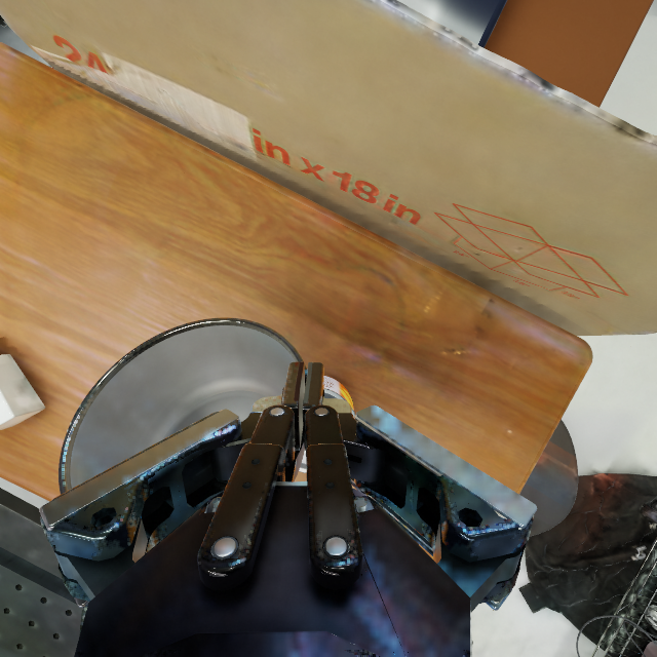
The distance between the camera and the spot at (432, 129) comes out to 23.4 cm.
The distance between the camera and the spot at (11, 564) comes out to 35.9 cm.
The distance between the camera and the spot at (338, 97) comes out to 24.5 cm.
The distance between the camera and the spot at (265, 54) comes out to 23.9 cm.
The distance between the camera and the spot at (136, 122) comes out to 33.5 cm.
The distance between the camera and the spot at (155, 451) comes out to 12.0 cm.
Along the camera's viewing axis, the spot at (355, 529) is 9.0 cm out.
